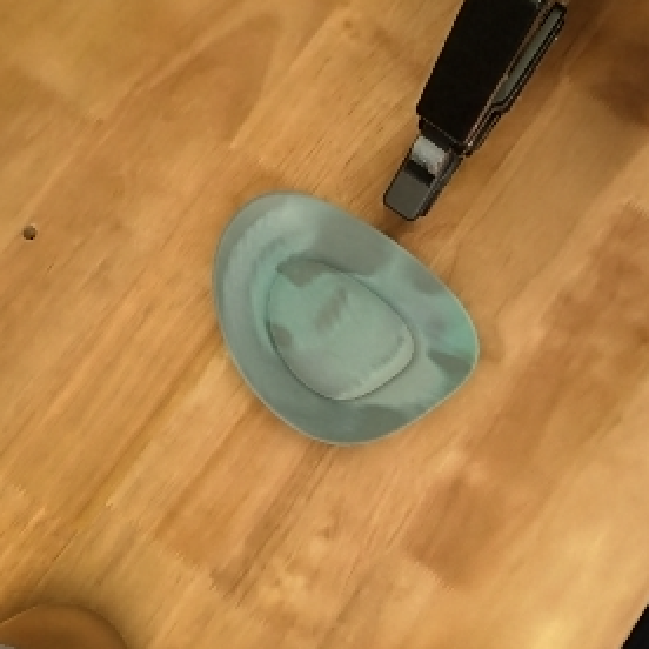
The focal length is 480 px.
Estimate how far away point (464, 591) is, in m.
0.284
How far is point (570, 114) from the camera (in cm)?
31.6
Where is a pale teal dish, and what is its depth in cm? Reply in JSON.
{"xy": [365, 358], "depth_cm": 29.5}
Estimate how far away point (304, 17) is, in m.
0.322
